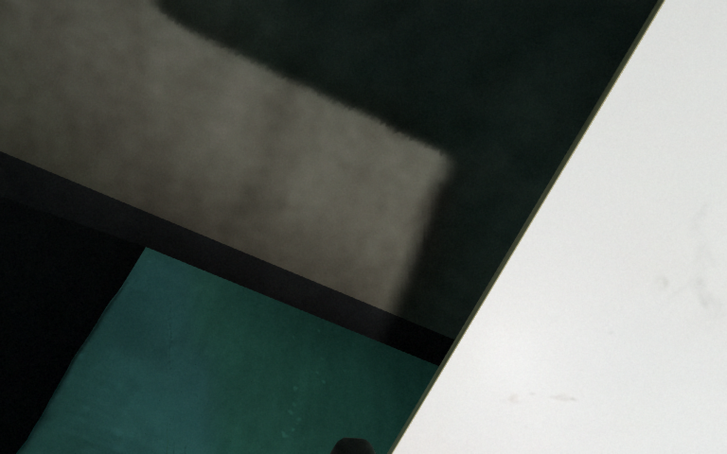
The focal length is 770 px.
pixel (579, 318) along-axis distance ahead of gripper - 231 millimeters.
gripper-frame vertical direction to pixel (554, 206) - Down.
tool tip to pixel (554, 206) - 251 millimeters.
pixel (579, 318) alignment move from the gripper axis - Right: 102 millimeters and down: 112 millimeters.
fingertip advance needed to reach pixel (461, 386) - 232 millimeters.
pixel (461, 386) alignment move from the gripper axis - Right: 47 millimeters and down: 152 millimeters.
